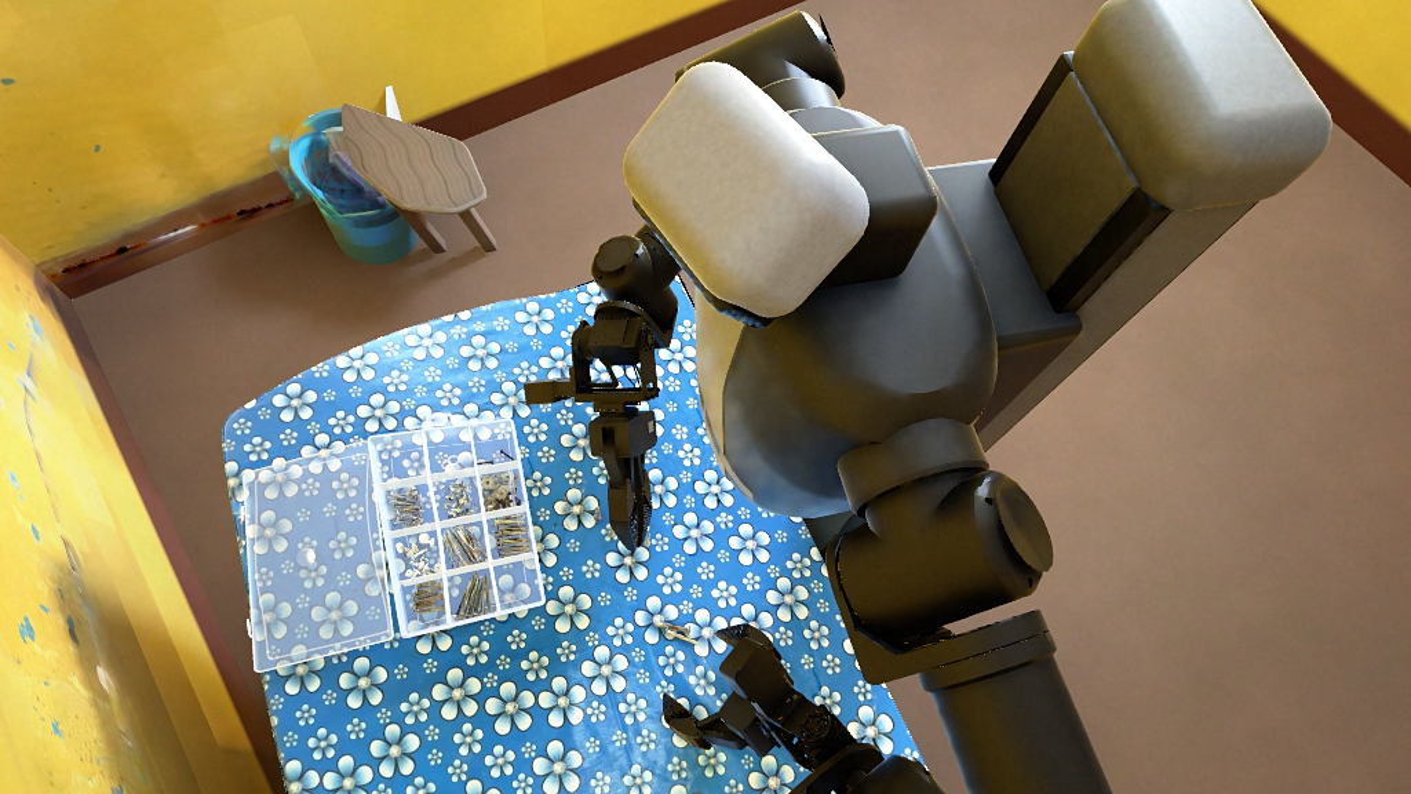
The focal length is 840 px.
Edge to edge, the clear organizer box at <309, 600> spans thirty-seven centimetres.
